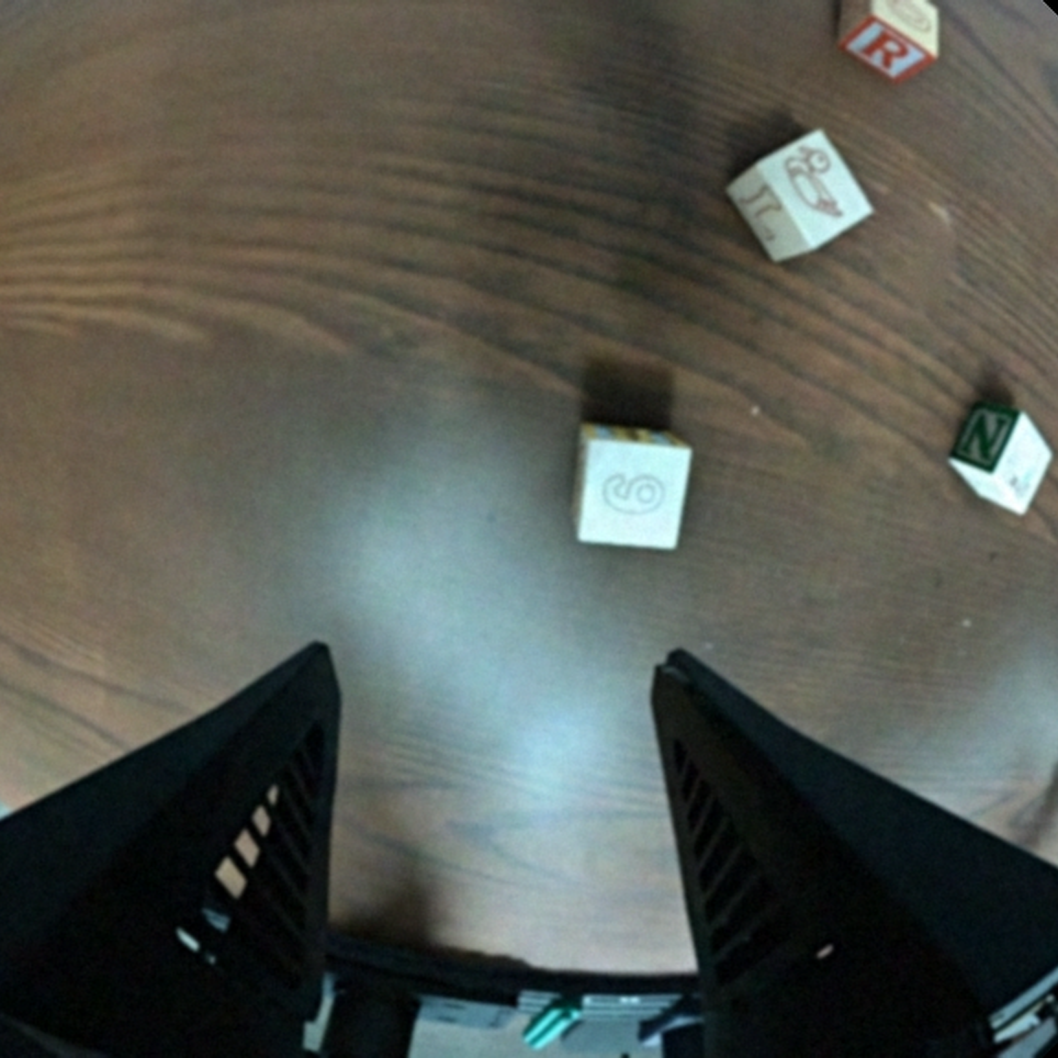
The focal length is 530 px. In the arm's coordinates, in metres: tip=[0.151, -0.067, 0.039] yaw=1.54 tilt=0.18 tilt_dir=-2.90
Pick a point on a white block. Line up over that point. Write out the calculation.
White block: at (643, 491)
Where the gripper would land: (522, 516)
Gap right in the image: about 0.035 m
Gap up in the image: about 0.017 m
Image right, in the arm's axes = (cos(yaw), sin(yaw)) = (cos(1.54), sin(1.54)) = (0.031, 1.000)
Image up, in the arm's axes = (-sin(yaw), cos(yaw)) = (-1.000, 0.031)
Move = gap right * image right + gap up * image up = 0.035 * (0.031, 1.000) + 0.017 * (-1.000, 0.031) = (-0.016, 0.036) m
Target = tip + move = (0.151, -0.067) + (-0.016, 0.036) = (0.135, -0.031) m
Distance to move = sqrt((-0.016)^2 + 0.036^2) = 0.039 m
Lined up before moving (within 0.02 m)? 0.039 >= 0.02, so no
